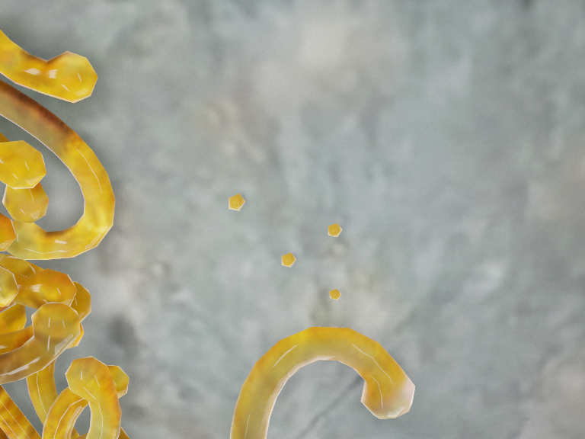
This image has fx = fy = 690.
- What is the true 3D distance from pixel (41,123) to the curly yellow-orange strands near (91,380)? Report lengths in metres.
- about 0.04m
- Report the depth value at the curly yellow-orange strands near (91,380). Report lengths in metres.
- about 0.12m
- Is it the case that pixel (44,419) lies farther from the camera than pixel (280,383)?
- yes
- If I'm looking through this camera, how far away is pixel (41,248)? Report lengths in metres.
- about 0.12m
